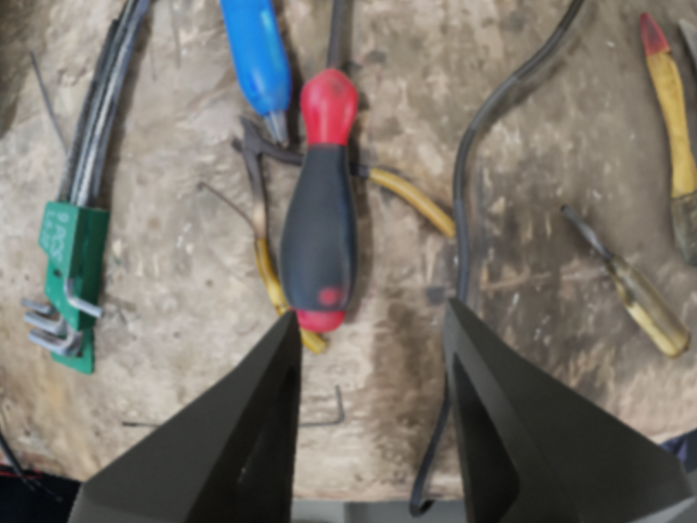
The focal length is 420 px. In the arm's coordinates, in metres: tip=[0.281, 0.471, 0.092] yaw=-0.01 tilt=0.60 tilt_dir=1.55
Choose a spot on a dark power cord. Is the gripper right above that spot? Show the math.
Dark power cord: pixel (460, 227)
Spot straight below the gripper: (368, 287)
Offset right in the picture ≈ 0.041 m
Offset up in the picture ≈ 0.026 m
Picture right, in the arm's axes = (cos(yaw), sin(yaw)) = (cos(-0.01), sin(-0.01)) = (1.000, -0.010)
Picture up, in the arm's axes = (-sin(yaw), cos(yaw)) = (0.010, 1.000)
Move = offset right * picture right + offset up * picture up = 0.041 * (1.000, -0.010) + 0.026 * (0.010, 1.000) = (0.041, 0.026) m
New position = tip + move = (0.281, 0.471) + (0.041, 0.026) = (0.322, 0.497) m
Length of the move = sqrt(0.041^2 + 0.026^2) = 0.049 m
Lined up (within 0.02 m)? 0.049 >= 0.02, so no
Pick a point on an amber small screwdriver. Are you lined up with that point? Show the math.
Amber small screwdriver: pixel (654, 327)
Spot straight below the gripper: (368, 287)
Offset right in the picture ≈ 0.149 m
Offset up in the picture ≈ -0.030 m
Picture right, in the arm's axes = (cos(yaw), sin(yaw)) = (cos(-0.01), sin(-0.01)) = (1.000, -0.010)
Picture up, in the arm's axes = (-sin(yaw), cos(yaw)) = (0.010, 1.000)
Move = offset right * picture right + offset up * picture up = 0.149 * (1.000, -0.010) + (-0.030) * (0.010, 1.000) = (0.149, -0.031) m
New position = tip + move = (0.281, 0.471) + (0.149, -0.031) = (0.430, 0.440) m
Length of the move = sqrt(0.149^2 + (-0.031)^2) = 0.152 m
Lined up (within 0.02 m)? 0.152 >= 0.02, so no
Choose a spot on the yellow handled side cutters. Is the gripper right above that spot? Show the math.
Yellow handled side cutters: pixel (269, 279)
Spot straight below the gripper: (368, 287)
Offset right in the picture ≈ -0.046 m
Offset up in the picture ≈ 0.006 m
Picture right, in the arm's axes = (cos(yaw), sin(yaw)) = (cos(-0.01), sin(-0.01)) = (1.000, -0.010)
Picture up, in the arm's axes = (-sin(yaw), cos(yaw)) = (0.010, 1.000)
Move = offset right * picture right + offset up * picture up = -0.046 * (1.000, -0.010) + 0.006 * (0.010, 1.000) = (-0.046, 0.006) m
New position = tip + move = (0.281, 0.471) + (-0.046, 0.006) = (0.235, 0.477) m
Length of the move = sqrt((-0.046)^2 + 0.006^2) = 0.046 m
Lined up (within 0.02 m)? 0.046 >= 0.02, so no
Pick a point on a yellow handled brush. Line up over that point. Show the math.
Yellow handled brush: pixel (661, 59)
Spot straight below the gripper: (368, 287)
Offset right in the picture ≈ 0.177 m
Offset up in the picture ≈ 0.119 m
Picture right, in the arm's axes = (cos(yaw), sin(yaw)) = (cos(-0.01), sin(-0.01)) = (1.000, -0.010)
Picture up, in the arm's axes = (-sin(yaw), cos(yaw)) = (0.010, 1.000)
Move = offset right * picture right + offset up * picture up = 0.177 * (1.000, -0.010) + 0.119 * (0.010, 1.000) = (0.178, 0.117) m
New position = tip + move = (0.281, 0.471) + (0.178, 0.117) = (0.459, 0.588) m
Length of the move = sqrt(0.178^2 + 0.117^2) = 0.213 m
Lined up to begin with (within 0.02 m)? 0.213 >= 0.02, so no
